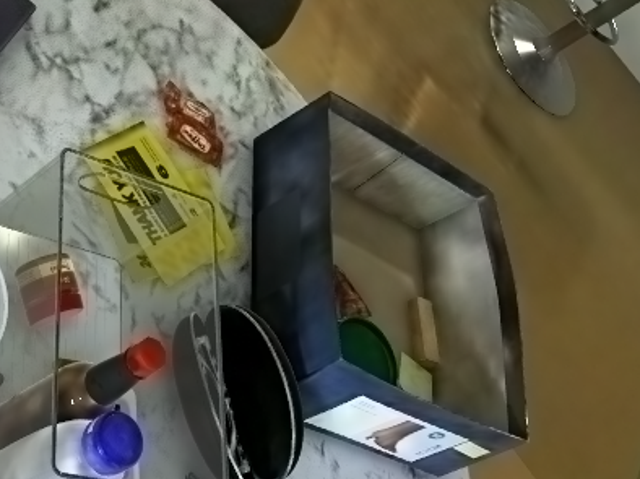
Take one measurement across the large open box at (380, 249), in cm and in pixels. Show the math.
True size ≈ 35.7 cm
Edge pixels: (370, 113), (397, 461)
Apparent size = √((397 - 370)² + (461 - 113)²) = 349 px
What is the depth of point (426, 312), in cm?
131.7
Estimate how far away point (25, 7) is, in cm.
108.1
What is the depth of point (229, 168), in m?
1.222
